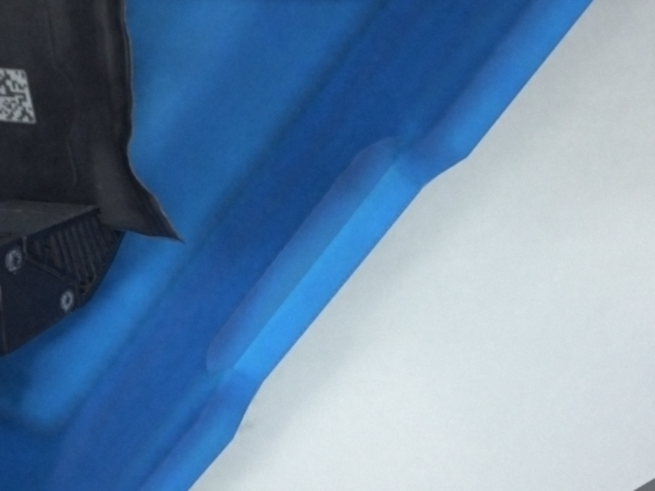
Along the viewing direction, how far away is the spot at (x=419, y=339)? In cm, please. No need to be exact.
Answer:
24
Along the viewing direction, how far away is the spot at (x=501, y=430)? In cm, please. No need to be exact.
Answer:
26
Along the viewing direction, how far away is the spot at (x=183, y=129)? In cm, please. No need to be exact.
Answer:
20
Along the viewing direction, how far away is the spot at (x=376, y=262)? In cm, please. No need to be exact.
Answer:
23
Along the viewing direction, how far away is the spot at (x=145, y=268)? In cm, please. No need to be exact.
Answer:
22
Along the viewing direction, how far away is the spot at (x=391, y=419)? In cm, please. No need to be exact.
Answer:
25
